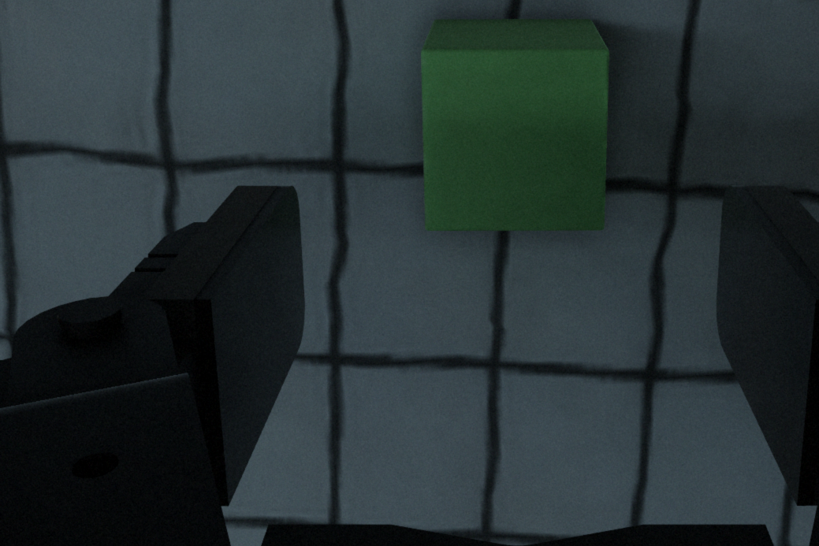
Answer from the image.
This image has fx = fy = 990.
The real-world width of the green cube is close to 3.4 cm.
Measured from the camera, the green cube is 18.5 cm away.
